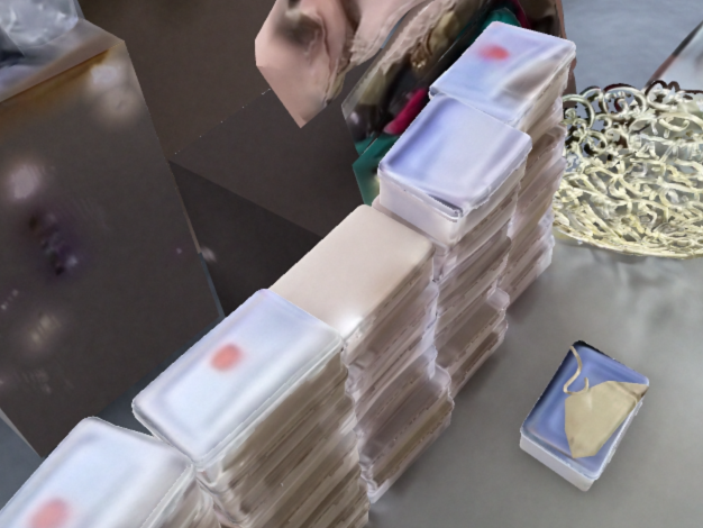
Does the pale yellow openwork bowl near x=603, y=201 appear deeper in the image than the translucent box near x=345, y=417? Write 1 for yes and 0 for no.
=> 1
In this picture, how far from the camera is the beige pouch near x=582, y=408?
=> ~56.4 cm
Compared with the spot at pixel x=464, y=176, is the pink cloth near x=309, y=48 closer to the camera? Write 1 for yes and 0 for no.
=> 0
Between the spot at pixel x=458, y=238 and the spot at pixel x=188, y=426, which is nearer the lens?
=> the spot at pixel x=188, y=426
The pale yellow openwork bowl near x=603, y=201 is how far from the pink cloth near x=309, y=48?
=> ~47.4 cm
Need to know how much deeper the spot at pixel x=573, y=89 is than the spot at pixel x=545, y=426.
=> ~65.6 cm
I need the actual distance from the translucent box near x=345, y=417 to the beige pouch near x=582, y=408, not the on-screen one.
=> ~21.8 cm
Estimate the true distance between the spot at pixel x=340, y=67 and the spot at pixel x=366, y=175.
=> ~16.9 cm
